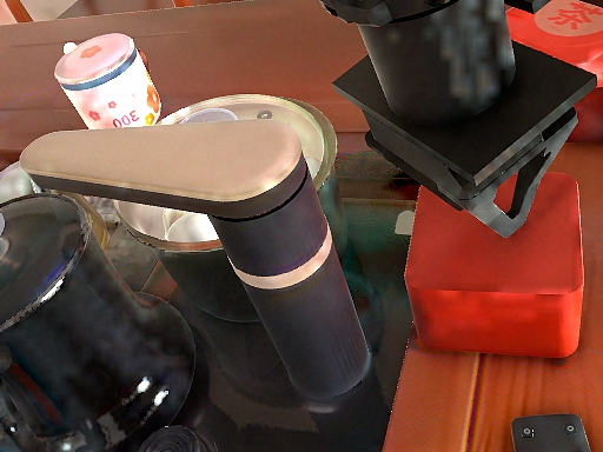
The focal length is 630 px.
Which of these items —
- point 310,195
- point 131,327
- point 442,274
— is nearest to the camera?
point 310,195

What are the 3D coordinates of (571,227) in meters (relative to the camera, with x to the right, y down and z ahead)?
(0.149, 0.001, 0.345)

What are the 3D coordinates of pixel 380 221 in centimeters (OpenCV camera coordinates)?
(6.5, -0.3, 51.0)

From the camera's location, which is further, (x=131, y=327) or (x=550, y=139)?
(x=131, y=327)

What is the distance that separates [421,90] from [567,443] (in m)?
0.19

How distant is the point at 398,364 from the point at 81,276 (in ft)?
0.69

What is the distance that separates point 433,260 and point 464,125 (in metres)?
0.11

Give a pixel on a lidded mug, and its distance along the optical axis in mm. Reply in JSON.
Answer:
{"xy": [116, 108], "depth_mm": 600}

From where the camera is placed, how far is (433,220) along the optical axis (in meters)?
0.38

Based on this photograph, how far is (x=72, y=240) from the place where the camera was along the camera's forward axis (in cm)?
36.0

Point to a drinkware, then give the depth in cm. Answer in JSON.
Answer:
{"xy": [95, 52], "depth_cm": 59.5}

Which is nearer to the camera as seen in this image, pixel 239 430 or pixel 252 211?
pixel 252 211

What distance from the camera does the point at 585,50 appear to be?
16.49 inches

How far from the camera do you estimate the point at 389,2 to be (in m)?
0.22

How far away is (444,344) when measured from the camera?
1.236 feet

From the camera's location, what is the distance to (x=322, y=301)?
1.127 ft

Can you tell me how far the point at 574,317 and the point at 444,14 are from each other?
0.626 feet

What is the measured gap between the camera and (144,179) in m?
0.30

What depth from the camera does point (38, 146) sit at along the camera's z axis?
352 mm
